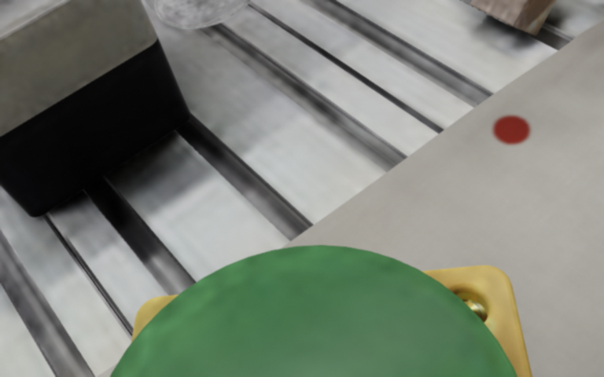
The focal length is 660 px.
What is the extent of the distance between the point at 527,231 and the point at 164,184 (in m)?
0.12

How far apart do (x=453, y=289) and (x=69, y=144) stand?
153 mm

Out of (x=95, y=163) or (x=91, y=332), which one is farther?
(x=95, y=163)

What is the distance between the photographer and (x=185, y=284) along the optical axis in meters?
0.22

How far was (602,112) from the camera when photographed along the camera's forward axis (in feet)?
0.69

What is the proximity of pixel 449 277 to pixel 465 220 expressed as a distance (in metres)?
0.08

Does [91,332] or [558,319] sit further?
[91,332]

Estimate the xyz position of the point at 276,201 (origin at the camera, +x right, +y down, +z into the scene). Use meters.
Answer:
(-0.009, 0.005, 0.232)

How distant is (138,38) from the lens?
0.21 metres

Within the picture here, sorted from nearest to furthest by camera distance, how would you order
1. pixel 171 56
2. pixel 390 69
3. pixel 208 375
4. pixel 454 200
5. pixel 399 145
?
pixel 208 375 < pixel 454 200 < pixel 399 145 < pixel 390 69 < pixel 171 56

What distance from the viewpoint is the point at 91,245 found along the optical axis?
224mm

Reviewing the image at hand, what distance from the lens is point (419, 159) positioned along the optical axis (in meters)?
0.21

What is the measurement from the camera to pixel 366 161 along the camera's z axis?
0.22 metres

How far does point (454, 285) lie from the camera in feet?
0.39

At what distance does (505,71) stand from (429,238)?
0.08 m

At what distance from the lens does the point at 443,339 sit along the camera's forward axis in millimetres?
89

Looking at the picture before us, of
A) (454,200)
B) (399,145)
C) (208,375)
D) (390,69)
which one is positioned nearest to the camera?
(208,375)

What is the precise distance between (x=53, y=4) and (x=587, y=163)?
0.17 m

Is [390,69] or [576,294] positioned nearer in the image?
[576,294]

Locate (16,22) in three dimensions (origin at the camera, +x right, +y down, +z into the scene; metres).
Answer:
(-0.083, -0.048, 0.191)

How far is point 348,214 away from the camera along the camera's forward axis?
0.21m

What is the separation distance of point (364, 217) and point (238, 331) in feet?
0.38

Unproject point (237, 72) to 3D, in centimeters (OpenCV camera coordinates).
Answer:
(-2.6, -4.6, 26.3)
